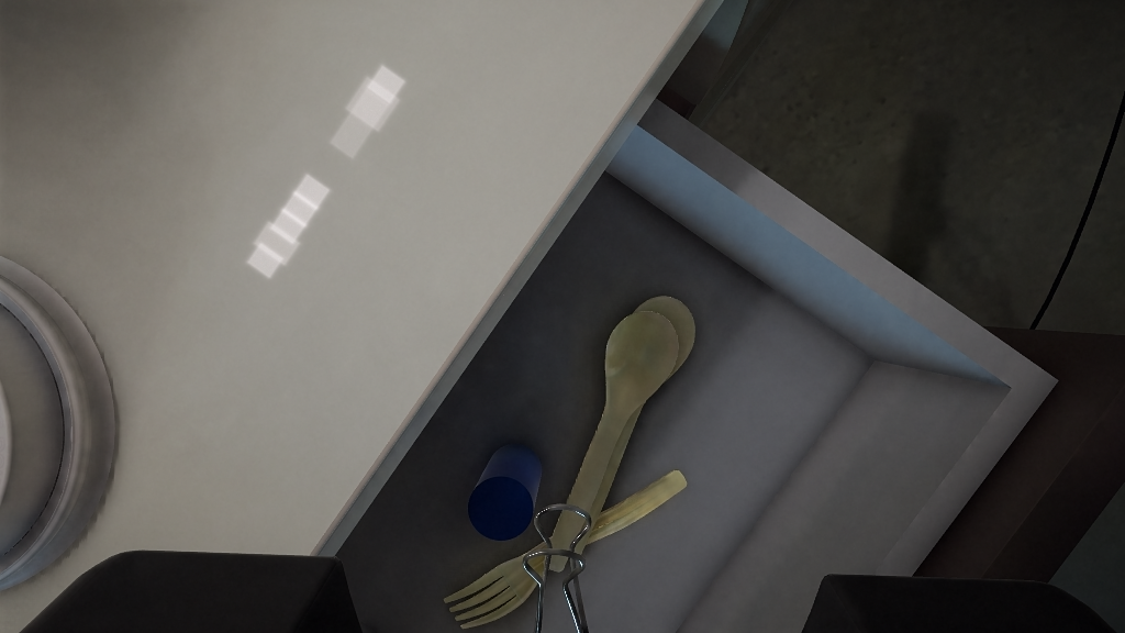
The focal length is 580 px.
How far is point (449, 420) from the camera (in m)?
0.32
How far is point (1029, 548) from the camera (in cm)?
19.2
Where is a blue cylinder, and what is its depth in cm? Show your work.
Location: (505, 492)
Edge pixels: (480, 478), (534, 506)
Span in pixels = √((534 − 480)² + (506 − 478)²) = 61 px
Actual span ≈ 2.8 cm
Distance = focal length × actual span ÷ span in pixels = 580 × 2.8 ÷ 61 = 26.6 cm
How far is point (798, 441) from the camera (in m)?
0.31
